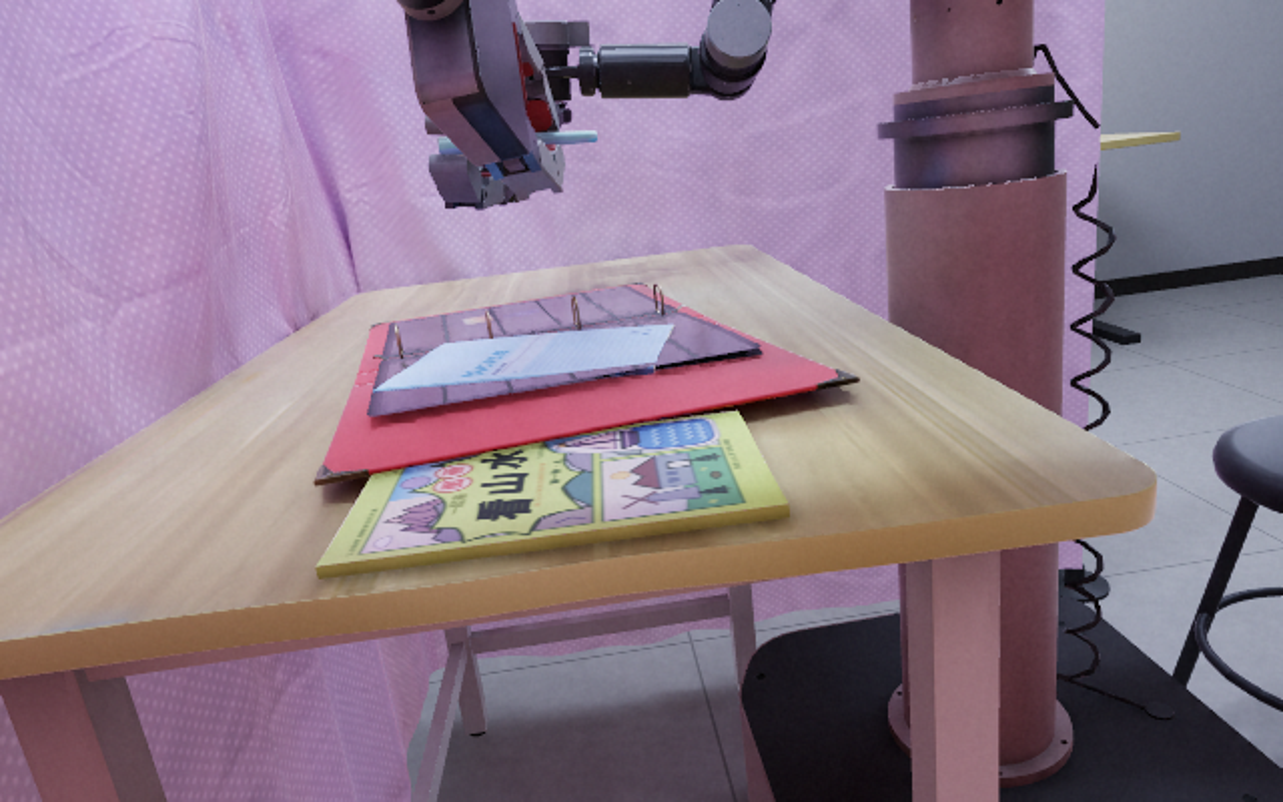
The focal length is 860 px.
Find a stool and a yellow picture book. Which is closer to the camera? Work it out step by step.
Stool: at (1259, 448), depth: about 104.6 cm
Yellow picture book: at (736, 480), depth: about 41.2 cm
Comparison: 41.2 < 104.6
Answer: yellow picture book
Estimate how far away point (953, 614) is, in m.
0.445
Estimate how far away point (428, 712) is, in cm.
150.0
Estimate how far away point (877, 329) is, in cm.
69.1
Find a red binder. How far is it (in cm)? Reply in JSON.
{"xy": [498, 410], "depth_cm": 56.1}
